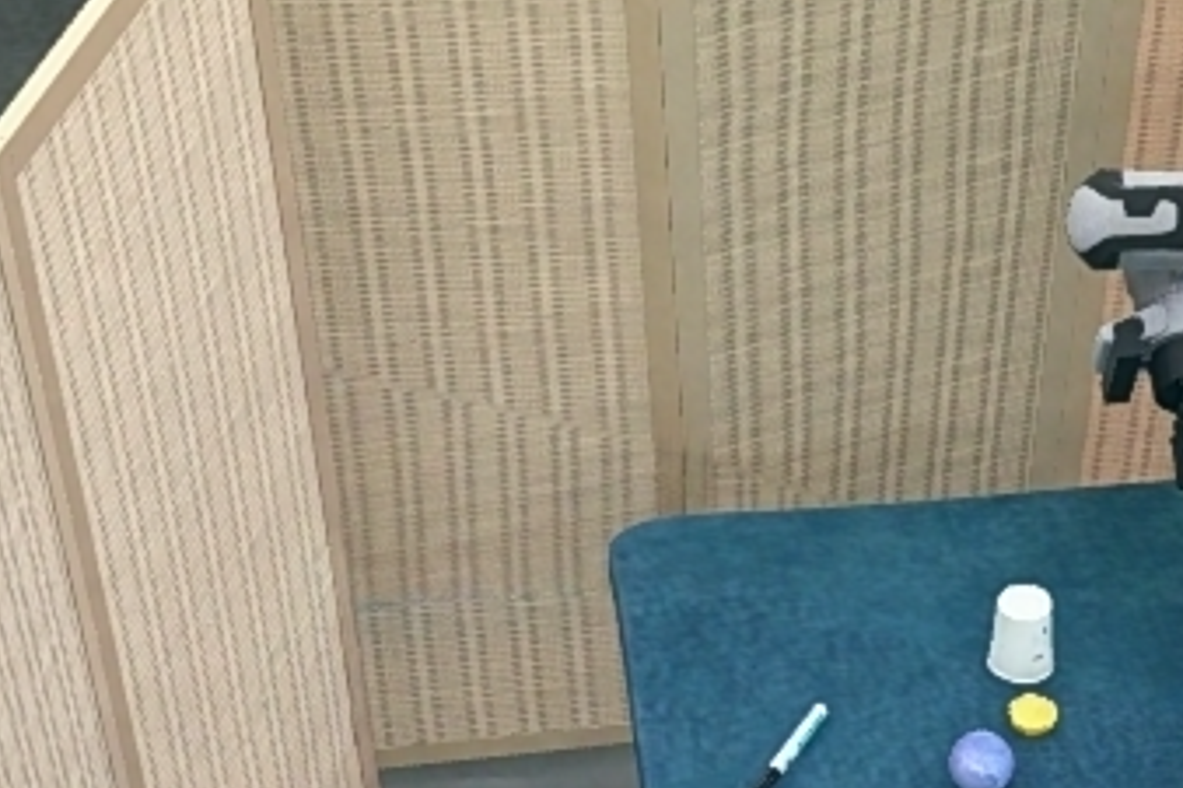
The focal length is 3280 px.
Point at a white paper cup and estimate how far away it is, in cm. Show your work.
Pixel: (1023, 649)
Edge pixels: (1020, 585), (1020, 682)
Apparent size = 682 − 585 = 97 px
Actual size ≈ 9.9 cm
Depth = focal length × actual size ÷ apparent size = 3280 × 9.9 ÷ 97 = 334.8 cm
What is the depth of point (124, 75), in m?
2.66
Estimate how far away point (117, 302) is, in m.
2.74
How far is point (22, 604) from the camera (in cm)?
258.9
